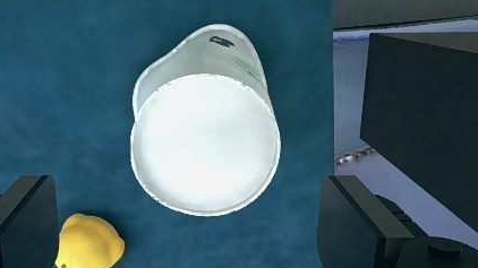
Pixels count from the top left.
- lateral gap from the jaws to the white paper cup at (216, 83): Right: 10 mm
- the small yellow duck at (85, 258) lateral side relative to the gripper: Left
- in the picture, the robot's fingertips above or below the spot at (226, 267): Above
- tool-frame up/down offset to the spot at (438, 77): Down: 22 mm
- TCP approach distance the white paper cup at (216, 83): 60 mm
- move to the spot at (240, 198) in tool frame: Right: 19 mm, down: 20 mm, forward: 60 mm
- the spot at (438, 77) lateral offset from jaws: Right: 236 mm
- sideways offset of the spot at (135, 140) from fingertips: Left: 19 mm
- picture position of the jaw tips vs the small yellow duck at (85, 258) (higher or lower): Higher
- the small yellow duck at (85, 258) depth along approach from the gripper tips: 108 mm
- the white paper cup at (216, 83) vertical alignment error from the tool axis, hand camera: Up: 23 mm
